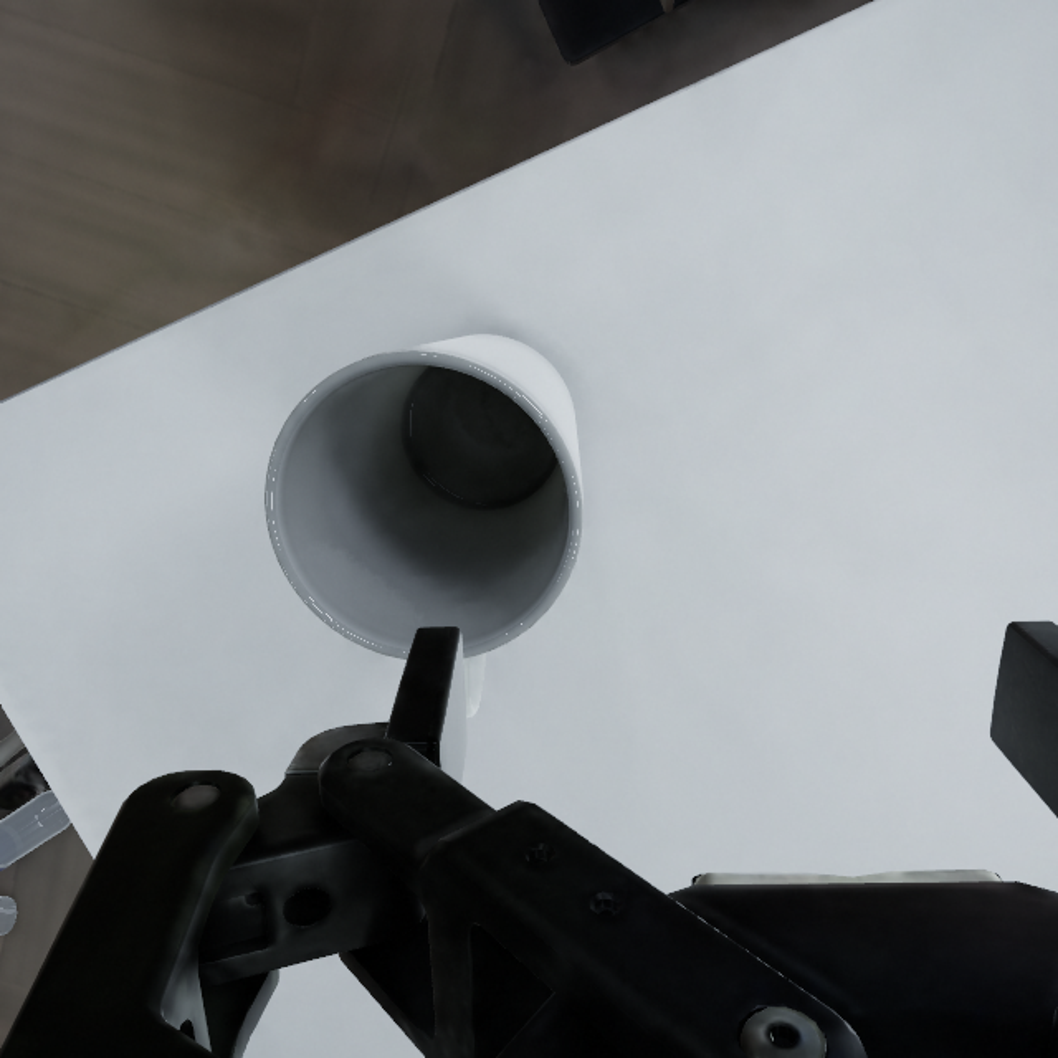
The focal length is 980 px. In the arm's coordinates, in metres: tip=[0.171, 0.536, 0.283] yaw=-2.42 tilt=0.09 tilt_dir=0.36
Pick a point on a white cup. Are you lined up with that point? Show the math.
White cup: at (422, 432)
Going straight down, the gripper lands at: (668, 417)
Gap right in the image ~ -0.092 m
Gap up in the image ~ -0.003 m
Image right, in the arm's axes = (cos(yaw), sin(yaw)) = (cos(-2.42), sin(-2.42)) = (-0.751, -0.661)
Image up, in the arm's axes = (-sin(yaw), cos(yaw)) = (0.661, -0.751)
Move = gap right * image right + gap up * image up = -0.092 * (-0.751, -0.661) + (-0.003) * (0.661, -0.751) = (0.067, 0.063) m
New position = tip + move = (0.171, 0.536) + (0.067, 0.063) = (0.238, 0.599) m
Length of the move = sqrt(0.067**2 + 0.063**2) = 0.092 m
Lined up (within 0.02 m)? 0.092 >= 0.02, so no
